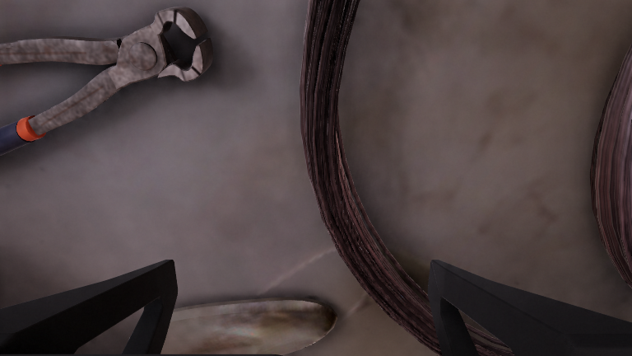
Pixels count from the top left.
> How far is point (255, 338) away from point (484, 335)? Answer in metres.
Somewhere around 0.146 metres.
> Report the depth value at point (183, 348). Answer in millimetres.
Roughly 289 millimetres from the viewpoint.
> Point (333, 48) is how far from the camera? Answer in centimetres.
About 18.2 centimetres from the camera.
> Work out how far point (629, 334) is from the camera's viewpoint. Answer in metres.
It's roughly 0.075 metres from the lens.
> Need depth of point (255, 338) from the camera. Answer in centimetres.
Around 28.5 centimetres.
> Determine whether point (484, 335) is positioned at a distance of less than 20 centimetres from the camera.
No.
